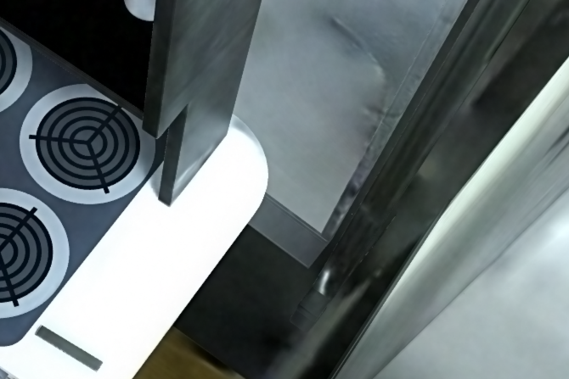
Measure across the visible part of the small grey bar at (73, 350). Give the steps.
Real span ~ 6.0 cm
Opposite edges: (37, 329), (100, 367)
Span in pixels = sqrt((100 - 37)**2 + (367 - 329)**2) = 74 px
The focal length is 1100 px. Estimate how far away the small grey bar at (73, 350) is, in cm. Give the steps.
Distance from the camera = focal length * real span / span in pixels = 1100 * 6.0 / 74 = 89.2 cm
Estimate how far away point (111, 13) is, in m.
0.769
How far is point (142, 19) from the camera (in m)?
0.768
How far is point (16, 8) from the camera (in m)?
0.757
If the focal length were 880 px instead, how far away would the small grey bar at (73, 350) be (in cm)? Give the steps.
Distance from the camera = focal length * real span / span in pixels = 880 * 6.0 / 74 = 71.4 cm
